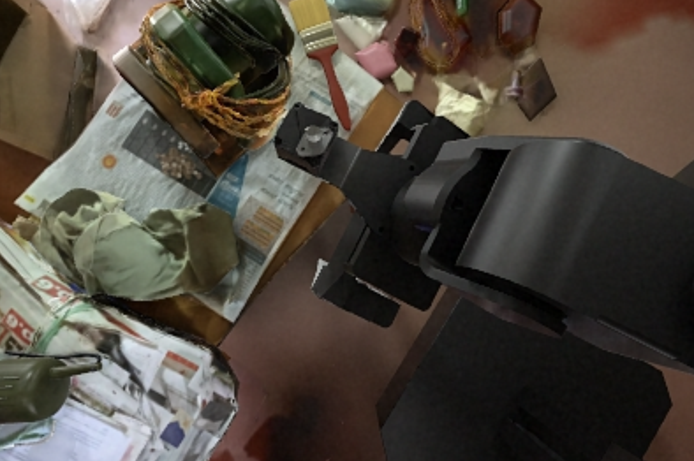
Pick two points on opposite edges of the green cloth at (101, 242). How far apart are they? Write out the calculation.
Actual size ≈ 33.3 cm
Opposite edges: (17, 234), (237, 257)
Size in pixels = √((237 − 17)² + (257 − 234)²) = 221 px
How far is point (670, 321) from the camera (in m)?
0.128
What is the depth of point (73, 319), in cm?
50.7
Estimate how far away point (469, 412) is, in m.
1.025
